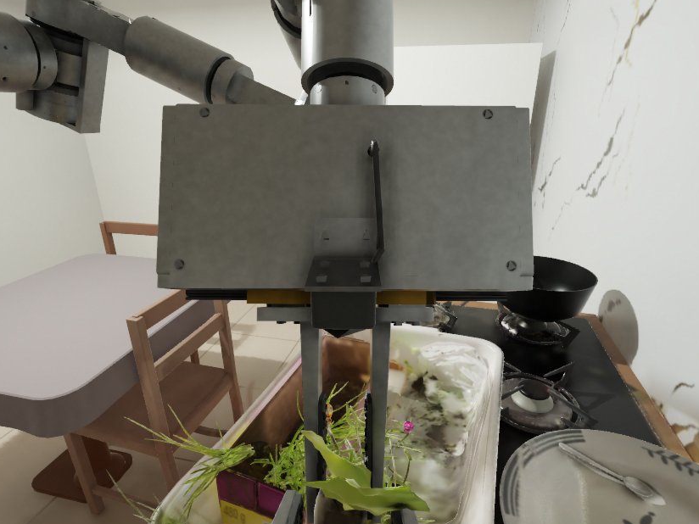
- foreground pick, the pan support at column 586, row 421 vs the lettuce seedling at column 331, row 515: lettuce seedling
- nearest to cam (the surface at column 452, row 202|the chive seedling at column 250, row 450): surface at column 452, row 202
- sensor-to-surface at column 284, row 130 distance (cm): 18.3
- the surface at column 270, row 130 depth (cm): 18.3
